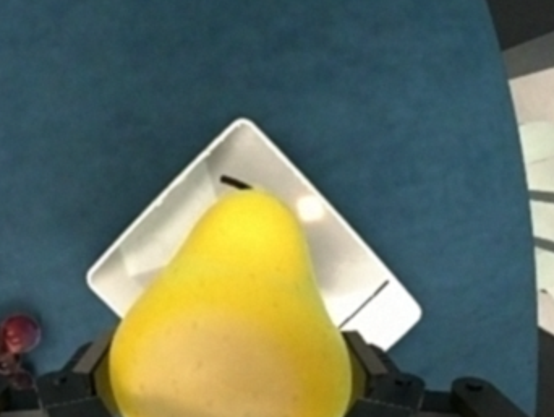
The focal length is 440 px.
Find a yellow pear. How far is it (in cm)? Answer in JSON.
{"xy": [222, 310], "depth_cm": 10.7}
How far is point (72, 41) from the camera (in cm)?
18.5
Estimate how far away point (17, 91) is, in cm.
18.8
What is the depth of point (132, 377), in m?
0.106
